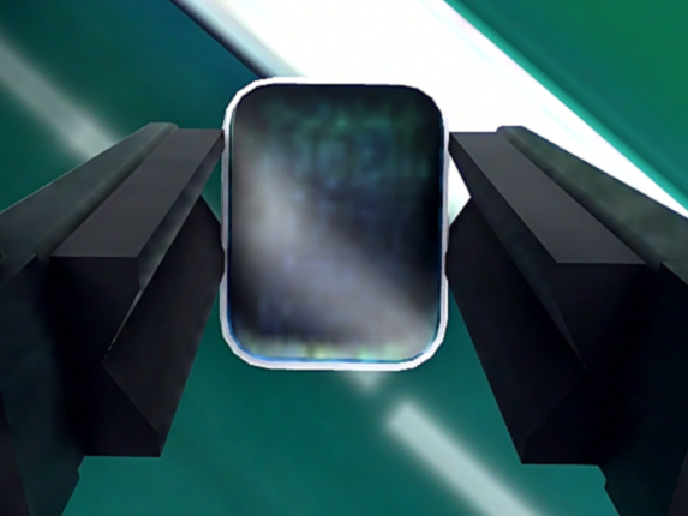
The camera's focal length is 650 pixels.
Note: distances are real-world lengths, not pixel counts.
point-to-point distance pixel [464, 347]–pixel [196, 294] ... 93mm.
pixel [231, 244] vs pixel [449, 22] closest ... Pixel [231, 244].
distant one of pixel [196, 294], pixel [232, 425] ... Pixel [232, 425].
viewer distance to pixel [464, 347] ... 164mm.
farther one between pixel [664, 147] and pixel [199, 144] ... Pixel [664, 147].
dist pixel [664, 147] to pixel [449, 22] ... 63mm.
